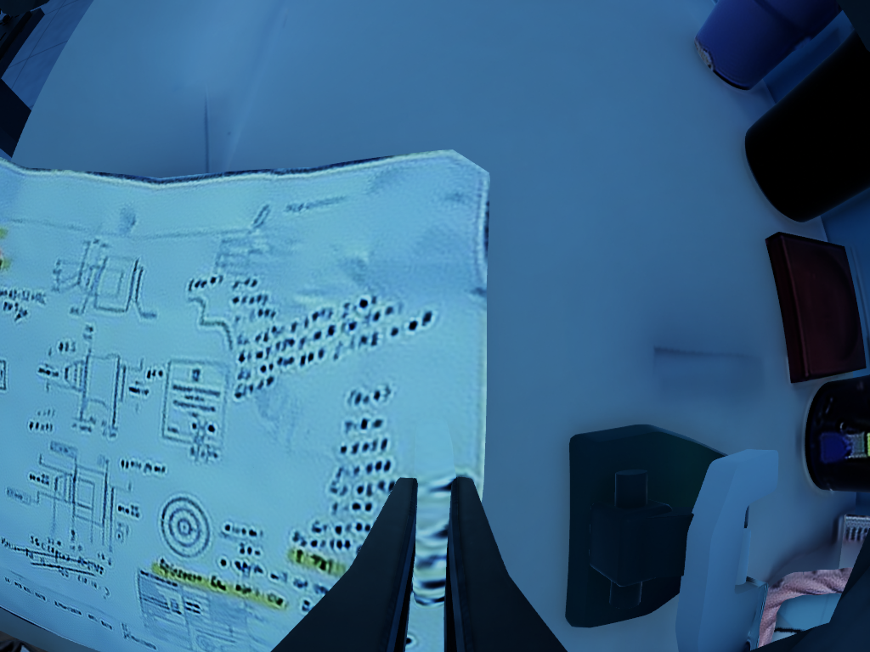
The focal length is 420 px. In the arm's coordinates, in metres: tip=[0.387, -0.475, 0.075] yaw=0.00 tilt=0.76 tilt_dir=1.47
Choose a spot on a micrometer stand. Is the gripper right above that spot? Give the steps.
Micrometer stand: at (634, 477)
Going straight down, the gripper lands at: (415, 455)
Error right in the image ~ 0.086 m
Error up in the image ~ -0.005 m
Image right, in the arm's axes = (cos(yaw), sin(yaw)) = (cos(0.00), sin(0.00)) = (1.000, 0.000)
Image up, in the arm's axes = (-sin(yaw), cos(yaw)) = (0.000, 1.000)
Move = error right * image right + error up * image up = 0.086 * (1.000, 0.000) + (-0.005) * (0.000, 1.000) = (0.086, -0.005) m
Target = tip + move = (0.387, -0.475) + (0.086, -0.005) = (0.473, -0.480) m
Distance to move = sqrt(0.086**2 + (-0.005)**2) = 0.086 m
Lined up (within 0.02 m)? 0.086 >= 0.02, so no
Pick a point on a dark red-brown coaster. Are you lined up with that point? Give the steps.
Dark red-brown coaster: at (828, 351)
Going straight down, the gripper lands at: (415, 455)
Error right in the image ~ 0.278 m
Error up in the image ~ 0.060 m
Image right, in the arm's axes = (cos(yaw), sin(yaw)) = (cos(0.00), sin(0.00)) = (1.000, 0.000)
Image up, in the arm's axes = (-sin(yaw), cos(yaw)) = (0.000, 1.000)
Move = error right * image right + error up * image up = 0.278 * (1.000, 0.000) + 0.060 * (0.000, 1.000) = (0.278, 0.060) m
Target = tip + move = (0.387, -0.475) + (0.278, 0.060) = (0.665, -0.415) m
Distance to move = sqrt(0.278**2 + 0.060**2) = 0.284 m
Lined up (within 0.02 m)? 0.284 >= 0.02, so no
